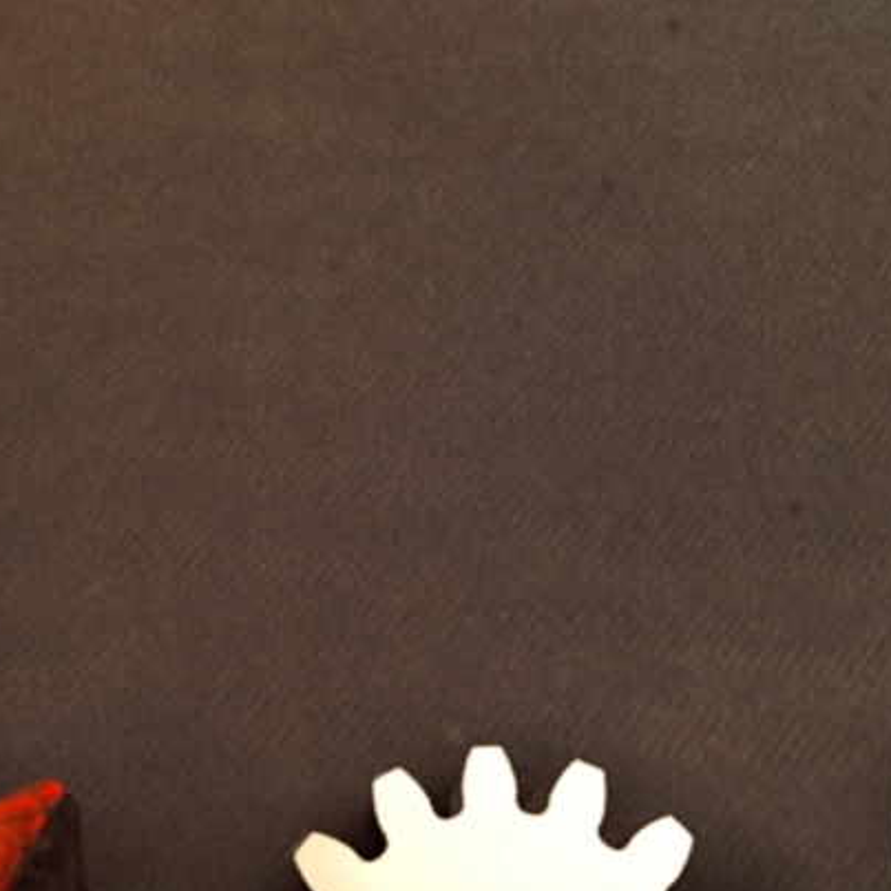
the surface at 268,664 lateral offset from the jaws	Left 0.020 m.
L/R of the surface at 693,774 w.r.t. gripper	Right.
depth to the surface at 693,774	0.122 m.
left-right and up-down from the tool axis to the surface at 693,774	Right 0.025 m, then down 0.014 m.
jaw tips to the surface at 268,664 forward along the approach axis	0.036 m.
